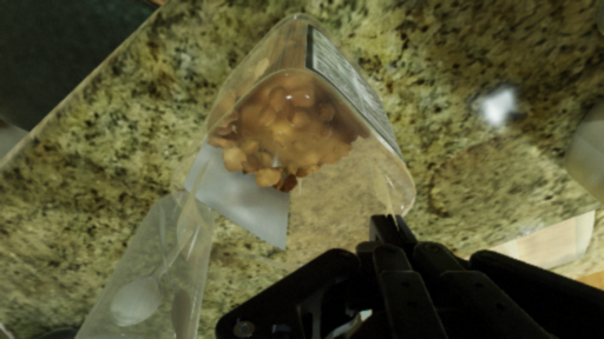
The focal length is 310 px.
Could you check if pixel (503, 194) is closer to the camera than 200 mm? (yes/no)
No
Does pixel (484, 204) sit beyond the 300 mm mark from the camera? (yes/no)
Yes
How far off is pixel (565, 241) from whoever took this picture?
I'd estimate 615 mm.
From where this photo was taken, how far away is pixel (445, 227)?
Close to 426 mm.
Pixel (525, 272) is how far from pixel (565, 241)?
My estimate is 694 mm.
